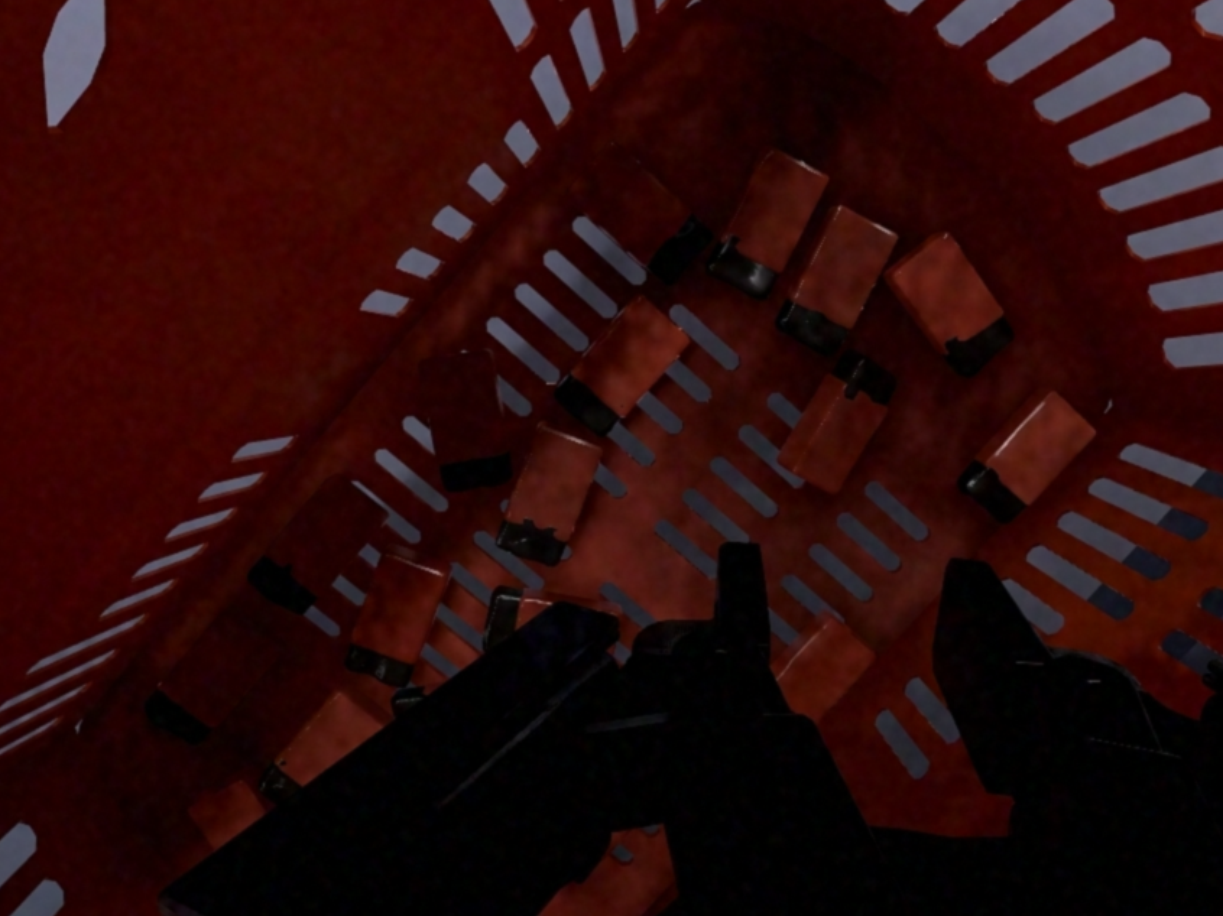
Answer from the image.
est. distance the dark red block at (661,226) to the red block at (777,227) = 0.04 m
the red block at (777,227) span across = 0.02 m
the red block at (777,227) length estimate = 0.04 m
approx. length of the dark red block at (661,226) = 0.04 m
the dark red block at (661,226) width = 0.02 m
